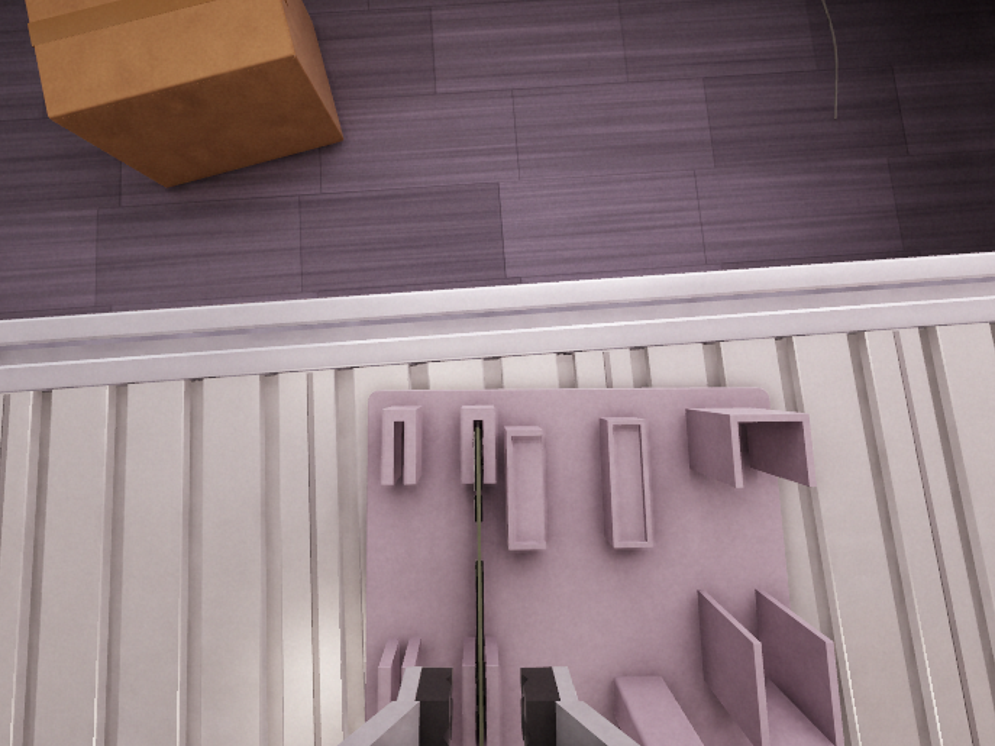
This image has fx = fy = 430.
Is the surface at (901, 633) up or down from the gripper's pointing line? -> Down
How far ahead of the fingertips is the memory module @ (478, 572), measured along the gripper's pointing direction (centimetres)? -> About 4.8 cm
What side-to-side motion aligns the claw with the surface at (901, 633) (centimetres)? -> Right 21.8 cm
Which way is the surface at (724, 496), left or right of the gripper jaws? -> Right
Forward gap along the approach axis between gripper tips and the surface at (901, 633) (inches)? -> About 3.8 in
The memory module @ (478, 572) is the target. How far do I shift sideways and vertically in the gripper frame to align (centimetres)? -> Left 0.3 cm; up 1.4 cm
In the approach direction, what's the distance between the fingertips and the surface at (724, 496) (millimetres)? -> About 80 mm
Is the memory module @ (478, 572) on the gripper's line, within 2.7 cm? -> Yes
